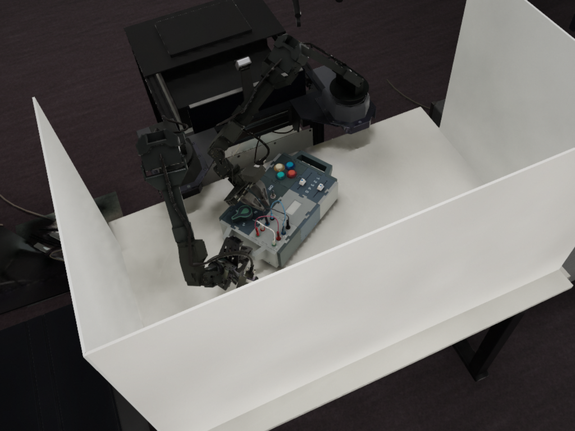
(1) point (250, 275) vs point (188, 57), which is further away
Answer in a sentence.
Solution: Of point (250, 275) and point (188, 57), the one sitting further away is point (188, 57).
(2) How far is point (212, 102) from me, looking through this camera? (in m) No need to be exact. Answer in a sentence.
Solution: Point (212, 102) is at a depth of 1.7 metres.
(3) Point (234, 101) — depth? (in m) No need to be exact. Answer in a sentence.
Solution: Point (234, 101) sits 1.7 metres from the camera.
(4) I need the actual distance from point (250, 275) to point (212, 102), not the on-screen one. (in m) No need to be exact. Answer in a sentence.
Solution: The distance of point (250, 275) from point (212, 102) is about 0.6 metres.
